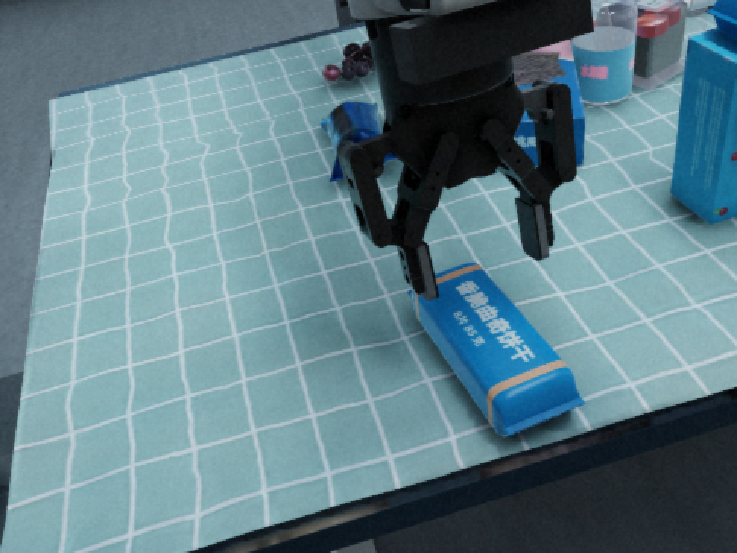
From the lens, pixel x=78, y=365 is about 22.3in away.
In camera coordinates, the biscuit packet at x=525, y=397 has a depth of 17.6in.
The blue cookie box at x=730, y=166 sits 22.2in from the camera.
